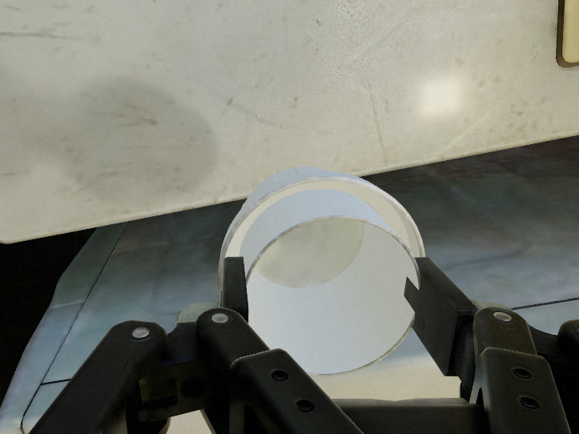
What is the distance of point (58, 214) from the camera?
1.077 feet

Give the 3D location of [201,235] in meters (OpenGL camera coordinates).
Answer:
(-0.100, -0.021, -0.540)

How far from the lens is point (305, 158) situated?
1.103 ft

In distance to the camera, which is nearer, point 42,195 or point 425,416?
point 425,416

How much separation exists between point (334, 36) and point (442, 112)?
89mm

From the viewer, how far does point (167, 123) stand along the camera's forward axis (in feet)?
1.038

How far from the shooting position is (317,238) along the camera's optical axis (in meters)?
0.217

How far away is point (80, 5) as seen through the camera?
0.940ft

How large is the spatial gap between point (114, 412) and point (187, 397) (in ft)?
0.091

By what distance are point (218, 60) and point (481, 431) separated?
0.885 feet

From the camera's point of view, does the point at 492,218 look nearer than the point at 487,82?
No

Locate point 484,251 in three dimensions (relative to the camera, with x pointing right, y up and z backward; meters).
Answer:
(0.161, -0.029, -0.422)

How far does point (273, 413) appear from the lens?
0.267 ft

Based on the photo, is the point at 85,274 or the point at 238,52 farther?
the point at 85,274

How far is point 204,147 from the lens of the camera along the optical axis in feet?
1.066

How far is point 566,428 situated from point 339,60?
271 millimetres

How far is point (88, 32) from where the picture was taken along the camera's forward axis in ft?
0.958
